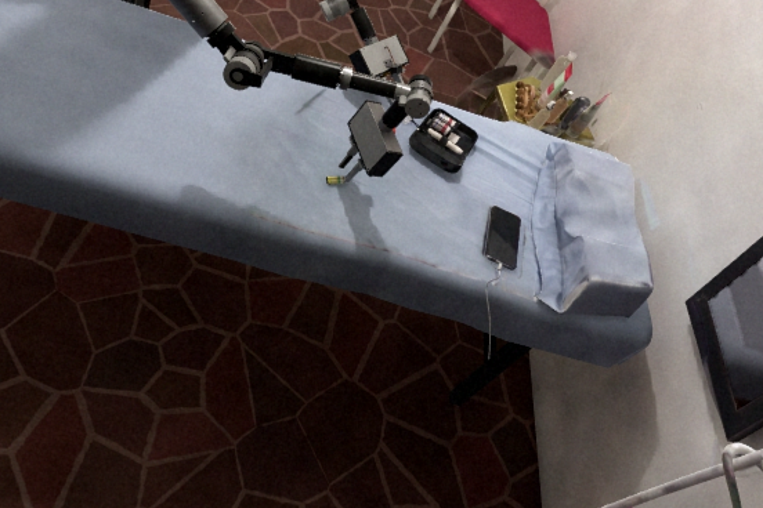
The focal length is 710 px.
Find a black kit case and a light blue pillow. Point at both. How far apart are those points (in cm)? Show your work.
Black kit case: at (434, 153), depth: about 178.4 cm
Light blue pillow: at (572, 265), depth: about 167.6 cm
Gap in the image plane: about 41.4 cm
Depth gap = 178.4 - 167.6 = 10.8 cm
Total distance = sqrt(gap in the image plane^2 + depth gap^2) = sqrt(41.4^2 + 10.8^2) = 42.8 cm
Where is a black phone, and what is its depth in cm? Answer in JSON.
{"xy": [501, 235], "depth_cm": 173.2}
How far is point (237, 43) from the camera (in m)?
1.375
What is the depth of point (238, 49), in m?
1.380
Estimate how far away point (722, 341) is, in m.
1.605
